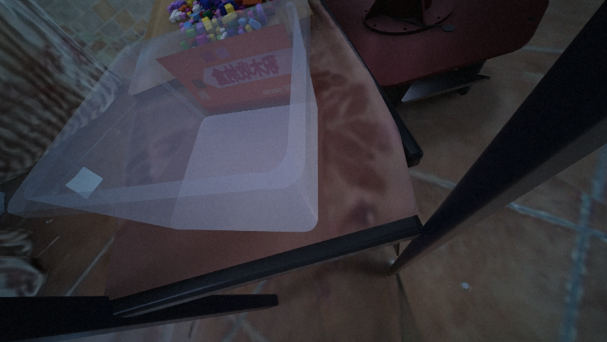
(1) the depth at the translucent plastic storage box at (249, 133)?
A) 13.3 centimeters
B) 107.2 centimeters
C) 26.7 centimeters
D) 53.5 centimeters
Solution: C
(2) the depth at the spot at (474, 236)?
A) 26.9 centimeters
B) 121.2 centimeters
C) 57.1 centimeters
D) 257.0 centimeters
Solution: C
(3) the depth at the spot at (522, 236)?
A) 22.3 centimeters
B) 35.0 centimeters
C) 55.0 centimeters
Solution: C
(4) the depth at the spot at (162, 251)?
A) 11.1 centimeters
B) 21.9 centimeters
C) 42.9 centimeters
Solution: B
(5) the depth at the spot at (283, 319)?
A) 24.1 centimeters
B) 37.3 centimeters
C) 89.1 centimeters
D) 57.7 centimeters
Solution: D
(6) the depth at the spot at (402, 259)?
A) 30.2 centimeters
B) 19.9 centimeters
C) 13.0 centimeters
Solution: A
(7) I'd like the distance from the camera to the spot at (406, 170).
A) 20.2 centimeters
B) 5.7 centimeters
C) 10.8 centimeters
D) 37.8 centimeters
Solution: A
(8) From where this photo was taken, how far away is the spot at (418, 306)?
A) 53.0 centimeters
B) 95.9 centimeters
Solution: A
